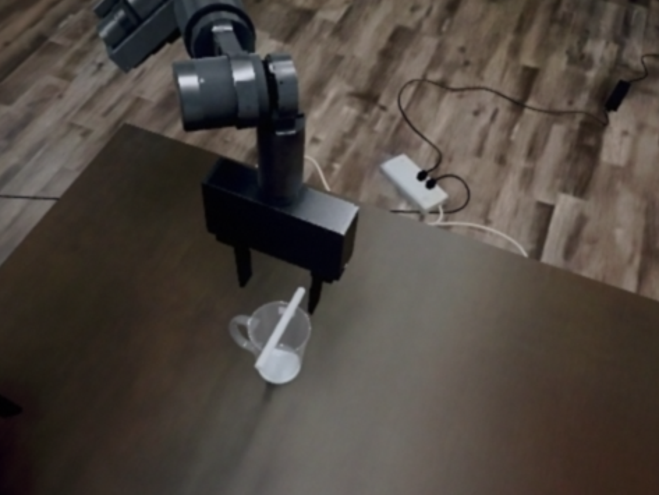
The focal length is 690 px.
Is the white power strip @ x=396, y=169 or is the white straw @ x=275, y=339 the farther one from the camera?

the white power strip

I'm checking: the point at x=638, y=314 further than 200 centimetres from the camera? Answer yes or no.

no

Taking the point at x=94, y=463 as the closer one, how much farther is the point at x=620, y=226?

approximately 138.3 centimetres

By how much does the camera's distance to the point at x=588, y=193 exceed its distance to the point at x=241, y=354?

approximately 135.9 centimetres

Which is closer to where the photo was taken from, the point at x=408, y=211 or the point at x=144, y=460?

the point at x=144, y=460

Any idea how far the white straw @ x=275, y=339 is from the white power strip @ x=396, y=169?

approximately 151.0 centimetres

